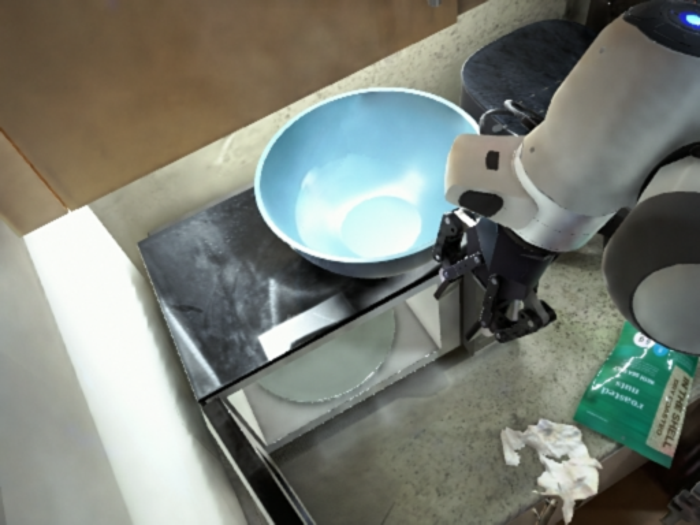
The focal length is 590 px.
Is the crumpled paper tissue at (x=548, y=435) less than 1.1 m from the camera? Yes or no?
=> Yes.
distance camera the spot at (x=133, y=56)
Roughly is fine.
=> ~0.45 m.
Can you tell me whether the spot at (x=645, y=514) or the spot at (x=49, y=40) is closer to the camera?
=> The spot at (x=49, y=40).
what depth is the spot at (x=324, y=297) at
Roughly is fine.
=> ~0.79 m.
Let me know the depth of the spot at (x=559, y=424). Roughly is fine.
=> ~0.90 m.
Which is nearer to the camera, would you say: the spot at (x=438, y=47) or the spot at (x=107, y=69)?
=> The spot at (x=107, y=69).
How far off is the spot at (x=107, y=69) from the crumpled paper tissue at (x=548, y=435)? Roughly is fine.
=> ~0.78 m.
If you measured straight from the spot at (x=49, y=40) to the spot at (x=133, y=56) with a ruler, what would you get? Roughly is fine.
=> ~0.06 m.
